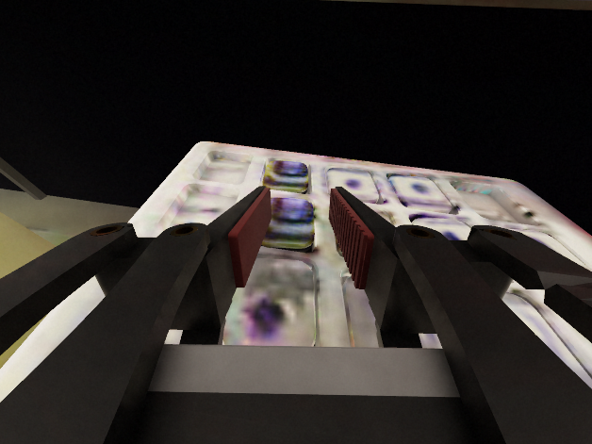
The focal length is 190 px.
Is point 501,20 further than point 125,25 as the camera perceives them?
No

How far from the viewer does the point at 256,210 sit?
8.4 cm

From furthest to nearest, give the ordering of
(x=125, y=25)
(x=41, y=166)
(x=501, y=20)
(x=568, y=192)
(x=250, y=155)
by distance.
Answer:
(x=41, y=166) > (x=568, y=192) > (x=125, y=25) > (x=501, y=20) > (x=250, y=155)

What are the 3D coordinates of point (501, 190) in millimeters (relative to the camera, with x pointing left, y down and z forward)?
(-200, -30, 179)

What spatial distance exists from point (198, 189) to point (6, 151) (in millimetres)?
1393

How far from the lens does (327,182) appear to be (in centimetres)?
17.6

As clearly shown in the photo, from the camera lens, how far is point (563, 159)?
505mm

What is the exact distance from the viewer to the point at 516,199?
0.170m

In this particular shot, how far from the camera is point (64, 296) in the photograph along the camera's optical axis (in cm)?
3.1

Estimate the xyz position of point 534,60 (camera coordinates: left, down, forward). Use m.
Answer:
(-0.495, -0.334, 0.386)

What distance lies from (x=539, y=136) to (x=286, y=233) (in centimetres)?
75.7

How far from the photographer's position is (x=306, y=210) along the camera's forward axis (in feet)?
0.474

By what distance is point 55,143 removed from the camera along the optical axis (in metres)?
0.758

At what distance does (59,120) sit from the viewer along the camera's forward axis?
0.675 meters

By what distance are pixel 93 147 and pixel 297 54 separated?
0.855 meters

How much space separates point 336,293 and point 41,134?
4.104 ft

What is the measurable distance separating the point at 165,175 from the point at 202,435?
3.149 ft

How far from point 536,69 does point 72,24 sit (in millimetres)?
1083

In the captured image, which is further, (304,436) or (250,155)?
(250,155)

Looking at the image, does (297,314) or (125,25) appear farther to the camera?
(125,25)

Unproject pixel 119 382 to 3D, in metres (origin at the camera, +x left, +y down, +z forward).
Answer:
(0.016, 0.014, 0.017)

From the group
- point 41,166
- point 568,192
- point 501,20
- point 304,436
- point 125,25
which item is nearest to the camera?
point 304,436

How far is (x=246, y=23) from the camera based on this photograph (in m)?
0.417
